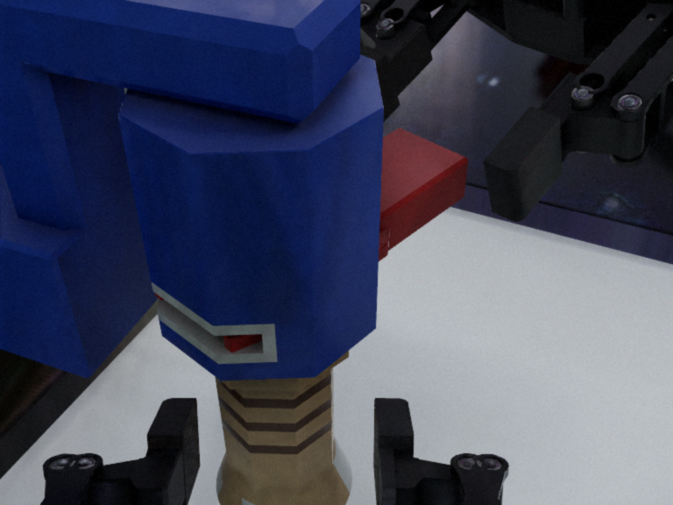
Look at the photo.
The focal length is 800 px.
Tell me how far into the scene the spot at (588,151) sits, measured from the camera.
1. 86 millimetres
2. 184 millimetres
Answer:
2. 184 millimetres
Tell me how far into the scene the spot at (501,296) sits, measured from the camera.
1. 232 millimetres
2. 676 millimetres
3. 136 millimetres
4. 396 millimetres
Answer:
4. 396 millimetres
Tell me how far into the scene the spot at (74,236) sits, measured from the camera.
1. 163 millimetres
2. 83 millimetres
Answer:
1. 163 millimetres
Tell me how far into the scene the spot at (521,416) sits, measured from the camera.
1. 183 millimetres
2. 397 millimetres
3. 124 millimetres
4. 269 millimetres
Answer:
2. 397 millimetres
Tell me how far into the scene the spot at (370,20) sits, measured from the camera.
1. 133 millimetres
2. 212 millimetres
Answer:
2. 212 millimetres
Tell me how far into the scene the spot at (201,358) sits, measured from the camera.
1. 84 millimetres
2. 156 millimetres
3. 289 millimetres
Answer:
2. 156 millimetres
